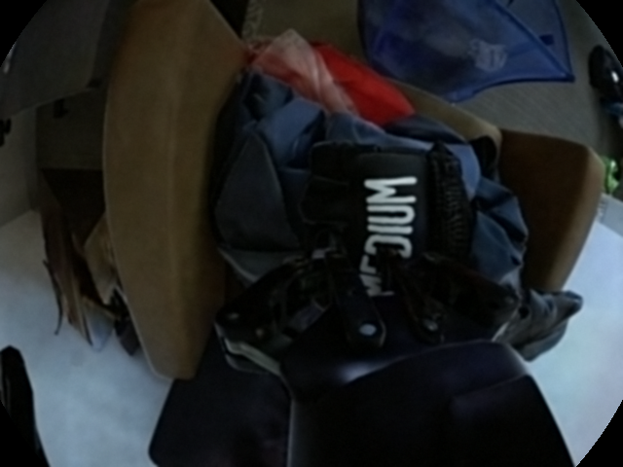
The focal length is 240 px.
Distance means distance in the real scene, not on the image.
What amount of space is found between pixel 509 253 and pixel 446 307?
172mm

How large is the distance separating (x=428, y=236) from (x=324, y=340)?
0.288 ft

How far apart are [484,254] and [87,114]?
149.5 cm

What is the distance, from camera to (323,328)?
82 mm

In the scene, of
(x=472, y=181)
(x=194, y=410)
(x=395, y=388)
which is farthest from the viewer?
(x=194, y=410)

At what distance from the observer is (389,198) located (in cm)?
13.4

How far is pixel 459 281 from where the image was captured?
0.10 m

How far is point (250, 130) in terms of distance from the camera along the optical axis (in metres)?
0.23

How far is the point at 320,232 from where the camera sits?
0.17 m

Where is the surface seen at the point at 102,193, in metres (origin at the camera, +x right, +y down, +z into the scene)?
(-0.659, -0.127, 0.561)

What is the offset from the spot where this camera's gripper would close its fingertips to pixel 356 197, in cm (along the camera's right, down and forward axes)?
(-0.1, -2.7, -2.4)

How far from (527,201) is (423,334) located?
0.47 meters

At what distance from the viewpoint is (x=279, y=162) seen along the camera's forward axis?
0.22 m

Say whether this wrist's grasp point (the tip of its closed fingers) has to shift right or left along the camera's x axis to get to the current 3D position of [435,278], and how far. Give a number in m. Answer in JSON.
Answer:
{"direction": "right", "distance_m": 0.042}

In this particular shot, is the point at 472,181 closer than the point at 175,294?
Yes

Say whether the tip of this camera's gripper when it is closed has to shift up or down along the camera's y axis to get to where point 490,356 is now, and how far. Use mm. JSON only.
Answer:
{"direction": "down", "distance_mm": 21}

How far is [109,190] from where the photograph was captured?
203 millimetres

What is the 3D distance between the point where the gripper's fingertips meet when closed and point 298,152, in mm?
125

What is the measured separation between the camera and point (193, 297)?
13.32 inches

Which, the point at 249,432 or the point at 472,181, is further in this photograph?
the point at 249,432

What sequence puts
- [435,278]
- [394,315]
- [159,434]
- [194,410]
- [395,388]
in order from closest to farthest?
[395,388]
[394,315]
[435,278]
[159,434]
[194,410]

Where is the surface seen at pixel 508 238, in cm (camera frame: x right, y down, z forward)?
(20.6, 0.6, 19.6)

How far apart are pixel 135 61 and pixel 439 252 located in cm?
30.5

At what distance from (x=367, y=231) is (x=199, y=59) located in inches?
9.36

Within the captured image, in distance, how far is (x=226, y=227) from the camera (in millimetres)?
278

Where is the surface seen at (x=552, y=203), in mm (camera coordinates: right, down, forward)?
(425, -52, 276)

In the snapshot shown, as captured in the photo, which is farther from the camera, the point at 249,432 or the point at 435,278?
the point at 249,432
